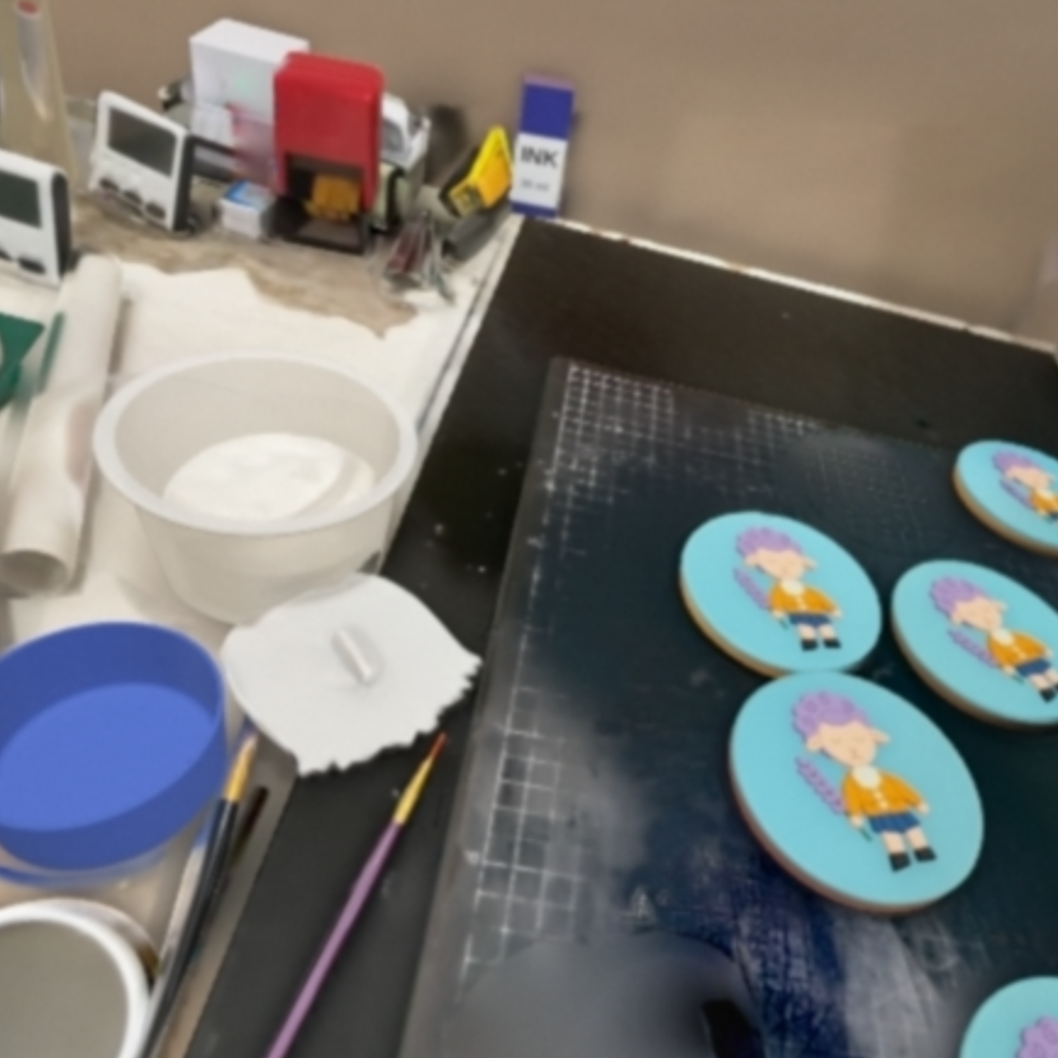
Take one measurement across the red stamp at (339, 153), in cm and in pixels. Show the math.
Physical span ≈ 6.5 cm
Edges: (273, 150), (380, 156)
Apparent span = √((380 - 273)² + (156 - 150)²) = 107 px
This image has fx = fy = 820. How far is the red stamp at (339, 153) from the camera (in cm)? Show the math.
Depth = focal length × physical span / apparent span = 820 × 6.5 / 107 = 49.8 cm
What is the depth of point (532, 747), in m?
0.302
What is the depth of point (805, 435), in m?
0.493
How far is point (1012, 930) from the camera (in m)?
0.294
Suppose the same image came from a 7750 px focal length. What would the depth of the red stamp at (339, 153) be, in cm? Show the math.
Depth = focal length × physical span / apparent span = 7750 × 6.5 / 107 = 470.8 cm
